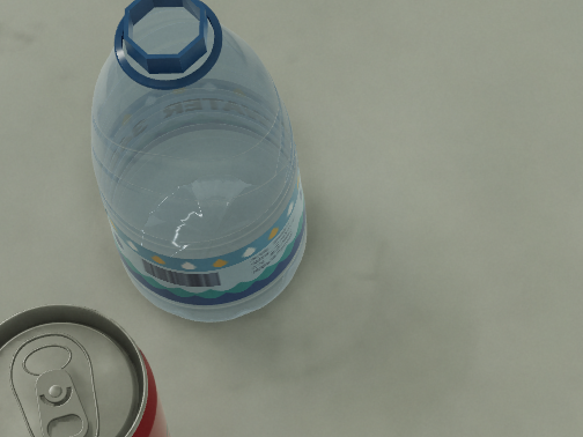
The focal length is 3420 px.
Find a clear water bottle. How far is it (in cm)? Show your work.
Position in the image: (175, 140)
Edge pixels: (95, 172), (292, 133)
Size in the image = √((292 − 95)² + (172 − 133)²) = 201 px
Physical size ≈ 6.4 cm
Distance from the camera = focal length × physical size / size in the image = 3420 × 6.4 / 201 = 108.9 cm
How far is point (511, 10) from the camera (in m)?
1.189
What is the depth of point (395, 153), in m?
1.170
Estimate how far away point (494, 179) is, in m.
1.162
